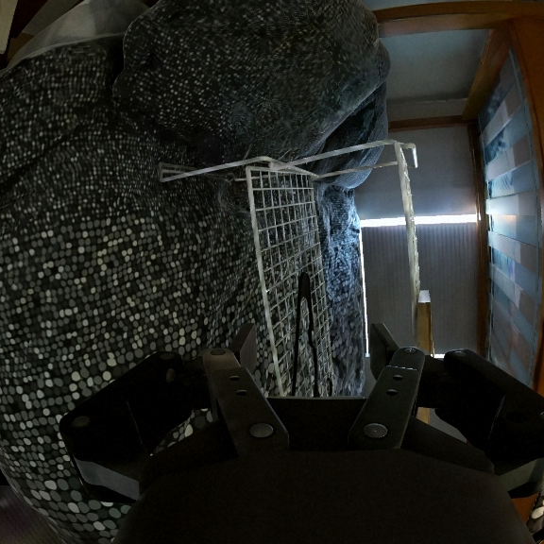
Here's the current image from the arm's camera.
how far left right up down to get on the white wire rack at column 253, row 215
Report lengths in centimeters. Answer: left by 7.3 cm; up by 6.2 cm
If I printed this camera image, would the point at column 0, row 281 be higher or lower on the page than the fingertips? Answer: higher
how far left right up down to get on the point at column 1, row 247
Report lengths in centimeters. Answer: left by 38.0 cm; up by 4.4 cm
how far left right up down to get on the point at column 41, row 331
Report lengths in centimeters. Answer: left by 33.9 cm; down by 6.6 cm
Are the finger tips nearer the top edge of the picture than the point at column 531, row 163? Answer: no
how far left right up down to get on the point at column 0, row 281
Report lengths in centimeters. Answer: left by 38.8 cm; up by 0.2 cm
